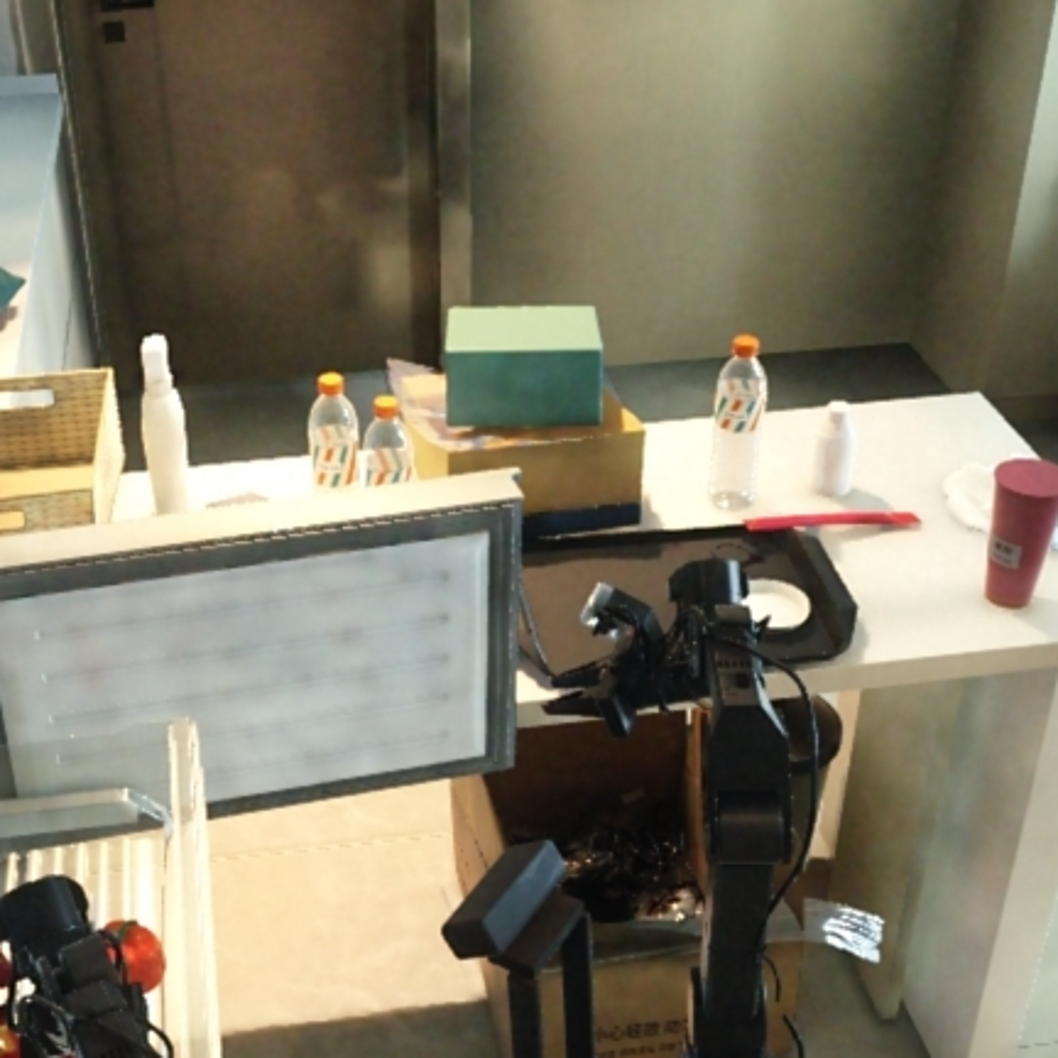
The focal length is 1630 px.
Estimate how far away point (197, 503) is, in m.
2.270
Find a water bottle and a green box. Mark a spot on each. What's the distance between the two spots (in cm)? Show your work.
Water bottle: at (378, 454), depth ≈ 207.6 cm
Green box: at (486, 368), depth ≈ 212.6 cm
Gap across the image ≈ 18.0 cm
Depth gap = 212.6 − 207.6 = 5.0 cm
Total distance = √(gap across the image² + depth gap²) = √(18.0² + 5.0²) = 18.7 cm
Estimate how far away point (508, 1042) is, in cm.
243.6
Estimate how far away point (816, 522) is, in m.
2.148
